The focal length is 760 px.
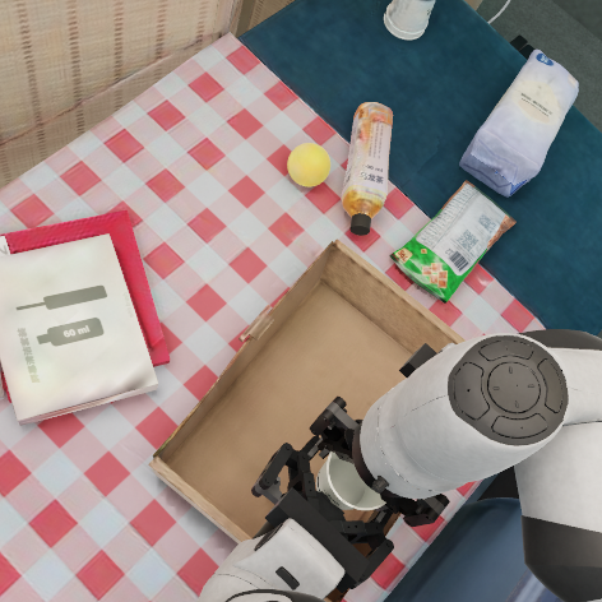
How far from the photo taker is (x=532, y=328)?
1117 millimetres

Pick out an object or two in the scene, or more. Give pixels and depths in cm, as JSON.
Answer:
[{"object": "snack bag", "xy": [453, 254], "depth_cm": 109.0}, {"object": "yellow ball", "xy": [301, 165], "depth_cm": 106.9}, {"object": "white product box", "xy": [78, 316], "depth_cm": 92.9}, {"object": "orange drink bottle", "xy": [360, 174], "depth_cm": 107.8}, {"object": "tissue pack", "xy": [517, 156], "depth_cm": 110.9}]

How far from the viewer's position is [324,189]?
112.5 cm

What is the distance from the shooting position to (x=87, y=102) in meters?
1.264

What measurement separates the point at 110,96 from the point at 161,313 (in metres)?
0.475

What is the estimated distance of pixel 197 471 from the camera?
0.932 meters

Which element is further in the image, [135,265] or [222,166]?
[222,166]

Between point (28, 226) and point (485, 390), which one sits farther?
point (28, 226)

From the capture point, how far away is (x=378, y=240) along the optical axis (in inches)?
43.83

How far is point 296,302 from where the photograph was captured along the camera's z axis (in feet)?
3.337

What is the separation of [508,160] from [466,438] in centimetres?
74.5

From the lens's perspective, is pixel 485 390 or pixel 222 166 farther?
pixel 222 166

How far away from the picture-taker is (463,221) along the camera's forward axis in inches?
44.00

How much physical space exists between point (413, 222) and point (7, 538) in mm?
694

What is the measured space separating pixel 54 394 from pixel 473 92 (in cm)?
82.1

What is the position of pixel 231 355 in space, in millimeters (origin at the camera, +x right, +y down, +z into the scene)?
(-91, 71, 999)

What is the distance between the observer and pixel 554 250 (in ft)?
3.861

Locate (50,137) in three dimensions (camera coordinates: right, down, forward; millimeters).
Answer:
(-436, -285, 1309)
